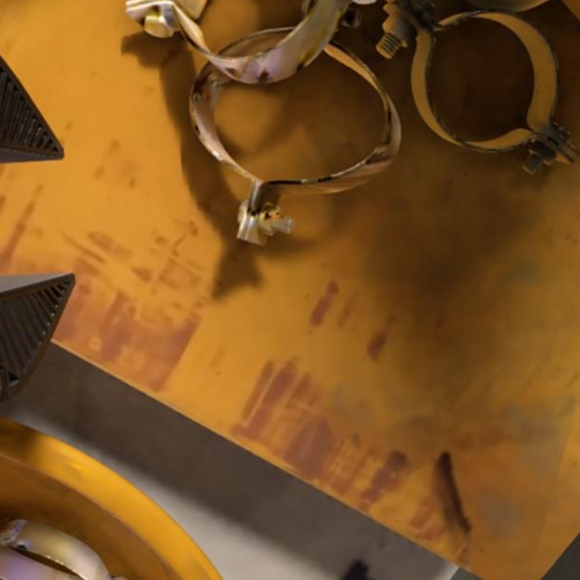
Looking at the spot at pixel (x=169, y=201) and the metal pipe clamp at (x=415, y=11), the camera sits closer to the metal pipe clamp at (x=415, y=11).
Comparing the spot at pixel (x=336, y=21) with the spot at pixel (x=520, y=181), the object at greater depth is the spot at pixel (x=520, y=181).
The camera is separated from the spot at pixel (x=64, y=378) by 16.2 inches.
Ranking the spot at pixel (x=20, y=480) and the spot at pixel (x=403, y=411) by depth, the farther comes out as the spot at pixel (x=20, y=480).
In camera coordinates, the spot at pixel (x=480, y=198) has a depth of 11.0 inches.
The spot at pixel (x=20, y=480) lies at a distance from the spot at pixel (x=169, y=201) of about 9.2 inches.
